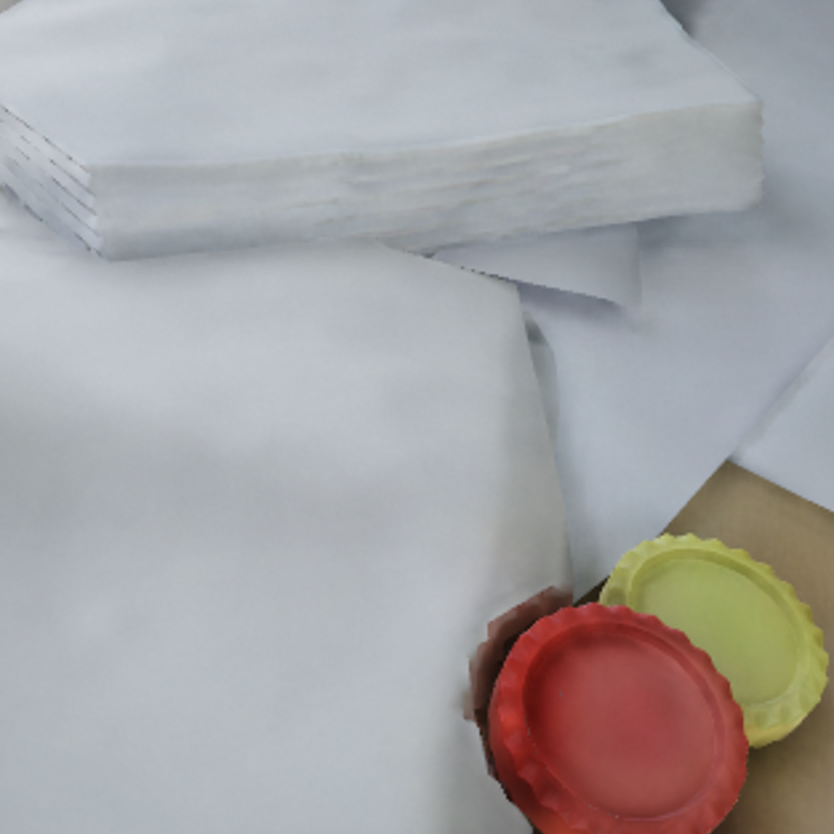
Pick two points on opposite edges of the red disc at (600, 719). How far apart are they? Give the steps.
Physical size ≈ 3.3 cm
Opposite edges: (488, 719), (743, 719)
Apparent size = 743 - 488 = 255 px
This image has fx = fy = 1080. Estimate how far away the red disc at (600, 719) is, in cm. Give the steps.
Depth = focal length · physical size / apparent size = 1080 · 3.3 / 255 = 14.0 cm
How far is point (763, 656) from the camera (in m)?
0.152
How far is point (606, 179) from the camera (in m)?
0.217
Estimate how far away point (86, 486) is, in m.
0.145
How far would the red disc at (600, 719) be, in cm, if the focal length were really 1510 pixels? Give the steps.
Depth = focal length · physical size / apparent size = 1510 · 3.3 / 255 = 19.5 cm
